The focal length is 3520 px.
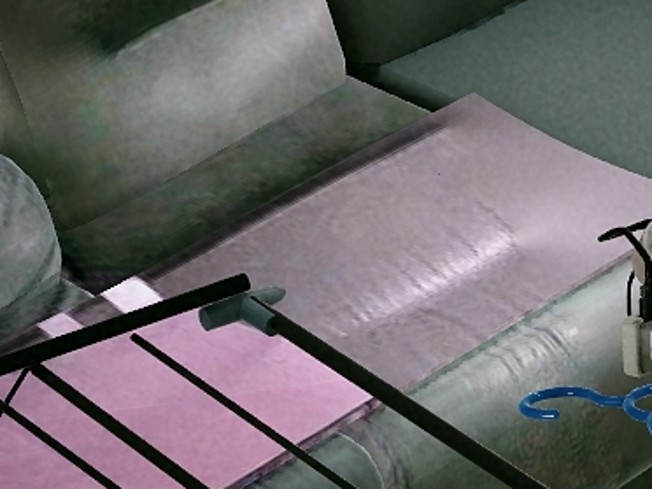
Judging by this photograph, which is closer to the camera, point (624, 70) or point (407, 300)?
point (407, 300)

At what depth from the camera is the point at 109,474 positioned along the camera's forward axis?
3.405m

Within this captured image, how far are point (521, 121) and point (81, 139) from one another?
1.617 ft

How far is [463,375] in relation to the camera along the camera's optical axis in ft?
11.542

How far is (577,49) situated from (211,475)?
926mm

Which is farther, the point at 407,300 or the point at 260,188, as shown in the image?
the point at 260,188

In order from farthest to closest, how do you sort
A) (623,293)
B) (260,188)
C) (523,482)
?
(260,188), (623,293), (523,482)

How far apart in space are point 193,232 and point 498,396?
0.470 metres

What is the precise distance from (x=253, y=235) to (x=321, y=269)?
10.5 cm

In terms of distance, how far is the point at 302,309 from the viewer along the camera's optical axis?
3.633 meters

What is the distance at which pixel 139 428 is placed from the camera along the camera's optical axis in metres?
3.471

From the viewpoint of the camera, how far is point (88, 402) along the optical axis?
275.3 cm

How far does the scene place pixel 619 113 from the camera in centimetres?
394.8

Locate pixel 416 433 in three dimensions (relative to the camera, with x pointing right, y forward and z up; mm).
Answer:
(89, 3461, -186)

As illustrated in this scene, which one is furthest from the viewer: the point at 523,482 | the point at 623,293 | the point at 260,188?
the point at 260,188

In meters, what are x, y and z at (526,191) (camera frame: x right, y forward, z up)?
(0.216, 3.793, 0.057)

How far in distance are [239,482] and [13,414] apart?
0.675 m

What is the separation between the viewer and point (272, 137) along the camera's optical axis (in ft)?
13.047

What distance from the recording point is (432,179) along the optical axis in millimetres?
3831

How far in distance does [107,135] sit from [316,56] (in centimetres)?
30.2

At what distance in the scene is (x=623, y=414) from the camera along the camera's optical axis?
3.650 m

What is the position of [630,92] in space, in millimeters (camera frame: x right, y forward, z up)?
(344, 3986, 173)
